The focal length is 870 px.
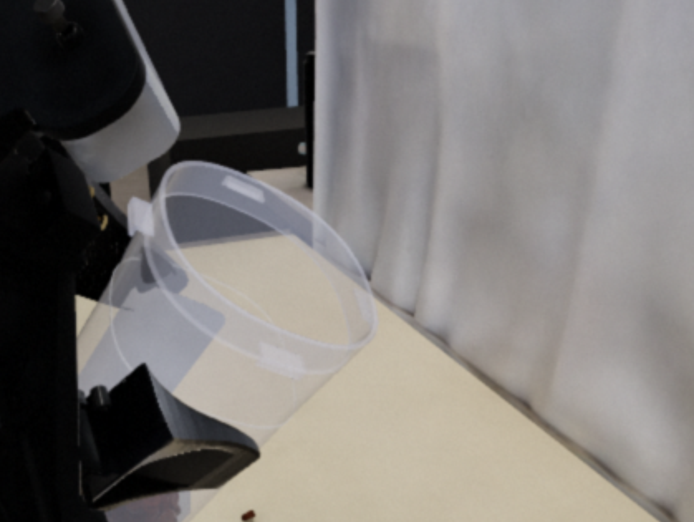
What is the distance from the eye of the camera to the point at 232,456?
26.2cm

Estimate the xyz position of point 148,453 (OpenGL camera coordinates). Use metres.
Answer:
(-0.048, -0.047, -0.205)

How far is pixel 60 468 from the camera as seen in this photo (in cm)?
18.7

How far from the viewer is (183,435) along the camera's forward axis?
0.222m

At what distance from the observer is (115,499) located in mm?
236

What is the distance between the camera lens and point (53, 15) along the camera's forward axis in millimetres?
166

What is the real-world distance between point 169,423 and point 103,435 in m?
0.017

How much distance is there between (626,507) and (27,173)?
1.257 ft

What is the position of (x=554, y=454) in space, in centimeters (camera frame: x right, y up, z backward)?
(12.2, -11.6, -52.8)

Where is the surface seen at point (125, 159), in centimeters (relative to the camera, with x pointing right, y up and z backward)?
(-4.7, 2.1, -18.3)

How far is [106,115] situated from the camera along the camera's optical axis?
0.531ft

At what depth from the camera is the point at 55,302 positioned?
206 mm

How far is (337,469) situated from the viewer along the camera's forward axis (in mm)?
507

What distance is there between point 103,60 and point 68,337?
70 millimetres

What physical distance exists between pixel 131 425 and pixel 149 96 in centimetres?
8.3

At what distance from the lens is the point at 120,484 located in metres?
0.241
